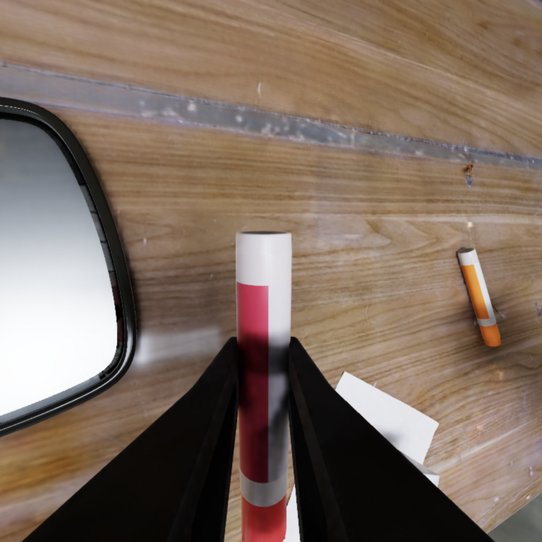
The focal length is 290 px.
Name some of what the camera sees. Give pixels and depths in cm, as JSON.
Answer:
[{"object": "red marker", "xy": [265, 449], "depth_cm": 9.8}, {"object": "orange marker", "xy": [473, 277], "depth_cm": 34.3}]

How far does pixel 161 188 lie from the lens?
0.210 m

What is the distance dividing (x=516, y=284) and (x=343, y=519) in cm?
49.5

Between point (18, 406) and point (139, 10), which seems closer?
point (18, 406)

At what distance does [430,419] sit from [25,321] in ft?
1.232

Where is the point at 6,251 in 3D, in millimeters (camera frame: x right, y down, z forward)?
(-151, -11, 168)

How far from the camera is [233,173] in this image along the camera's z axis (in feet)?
0.768

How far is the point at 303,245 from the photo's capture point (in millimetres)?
261

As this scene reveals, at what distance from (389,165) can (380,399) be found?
0.239 meters

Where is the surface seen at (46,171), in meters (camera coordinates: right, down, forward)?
(-0.135, -0.060, 0.177)

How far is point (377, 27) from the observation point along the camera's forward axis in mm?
305

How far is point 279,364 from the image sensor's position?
94 millimetres

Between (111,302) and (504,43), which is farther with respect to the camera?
(504,43)

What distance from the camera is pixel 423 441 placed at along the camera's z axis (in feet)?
1.044

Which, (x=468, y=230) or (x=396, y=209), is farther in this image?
(x=468, y=230)

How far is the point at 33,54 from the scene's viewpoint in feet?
0.591

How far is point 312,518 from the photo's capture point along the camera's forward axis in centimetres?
7.6

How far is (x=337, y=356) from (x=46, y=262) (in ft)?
0.771
